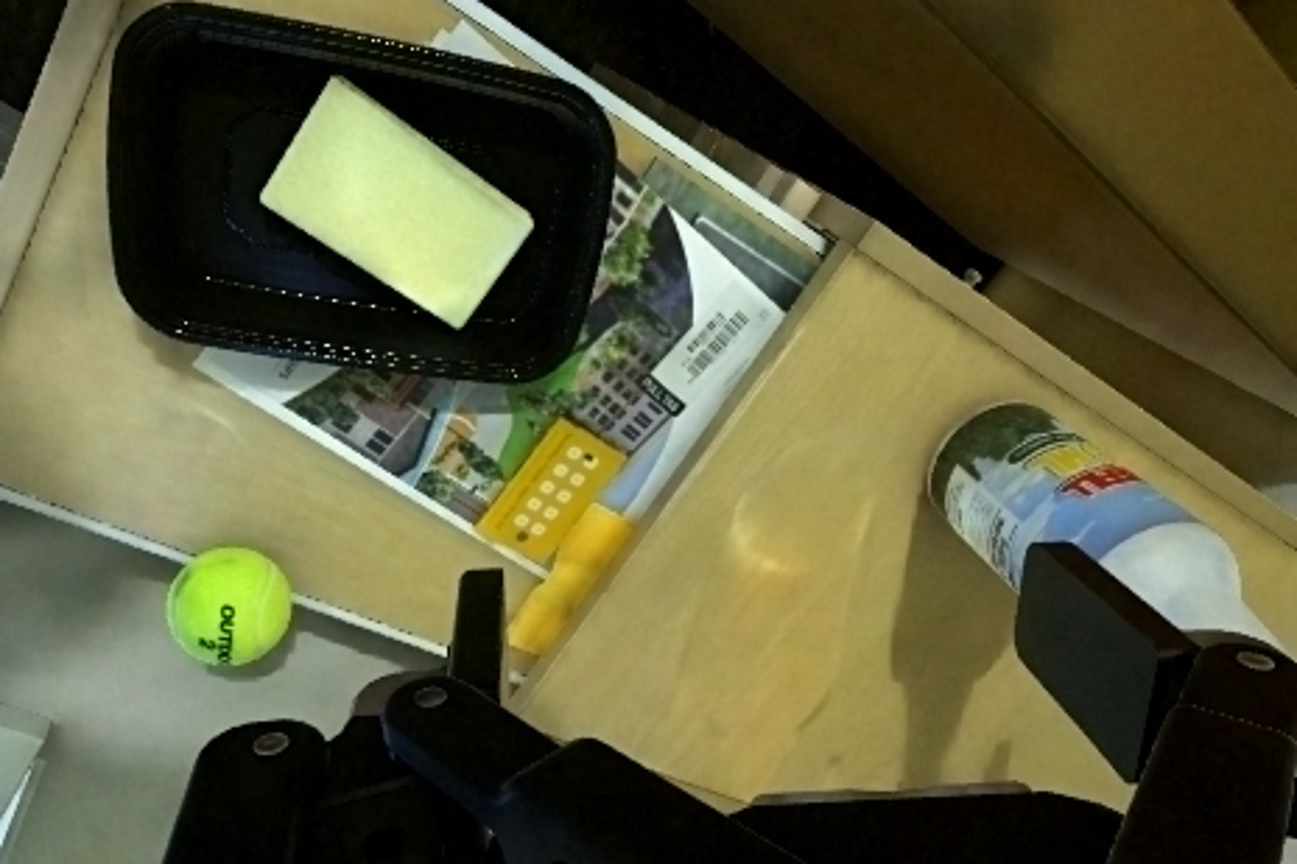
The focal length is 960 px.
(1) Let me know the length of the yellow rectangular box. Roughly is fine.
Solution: approximately 0.09 m
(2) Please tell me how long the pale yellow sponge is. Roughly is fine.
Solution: approximately 0.11 m
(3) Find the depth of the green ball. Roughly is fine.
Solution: approximately 0.52 m
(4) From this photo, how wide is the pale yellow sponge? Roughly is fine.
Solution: approximately 0.07 m
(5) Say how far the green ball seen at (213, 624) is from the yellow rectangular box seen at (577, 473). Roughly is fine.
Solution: approximately 0.22 m
